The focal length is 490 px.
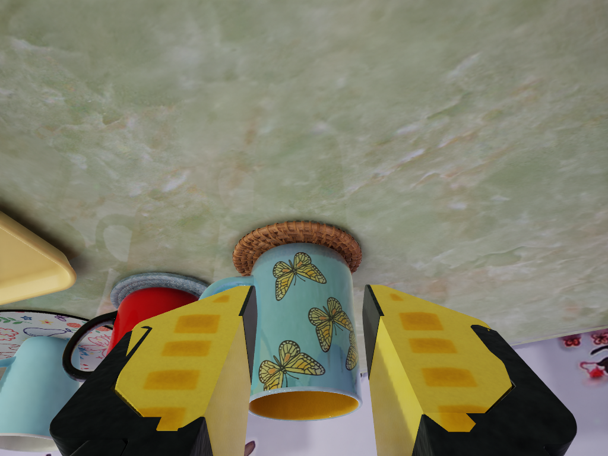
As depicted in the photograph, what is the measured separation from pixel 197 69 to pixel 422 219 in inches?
7.99

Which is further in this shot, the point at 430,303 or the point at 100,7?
the point at 100,7

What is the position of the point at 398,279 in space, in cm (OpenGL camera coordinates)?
(8.7, -4.8, -45.6)

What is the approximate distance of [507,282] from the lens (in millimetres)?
465

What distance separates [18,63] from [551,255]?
414 mm

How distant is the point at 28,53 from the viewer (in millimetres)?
250

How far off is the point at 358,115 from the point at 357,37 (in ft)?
0.170

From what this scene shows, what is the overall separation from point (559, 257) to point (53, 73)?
0.407 meters

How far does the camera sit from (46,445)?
53.2cm

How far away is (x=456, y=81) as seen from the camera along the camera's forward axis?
27.0 centimetres

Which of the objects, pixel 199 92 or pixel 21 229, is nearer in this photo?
pixel 199 92

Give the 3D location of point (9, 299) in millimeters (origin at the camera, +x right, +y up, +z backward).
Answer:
(-259, -63, -434)

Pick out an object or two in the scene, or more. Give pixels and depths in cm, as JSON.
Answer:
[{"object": "brown coaster", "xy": [333, 235], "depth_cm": 38.0}, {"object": "grey blue coaster", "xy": [179, 280], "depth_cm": 43.4}]

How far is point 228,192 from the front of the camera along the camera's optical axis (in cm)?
34.5

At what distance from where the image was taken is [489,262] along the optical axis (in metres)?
0.434

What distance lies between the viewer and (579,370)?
575mm

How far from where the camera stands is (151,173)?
0.327 metres

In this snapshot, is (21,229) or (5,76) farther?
(21,229)
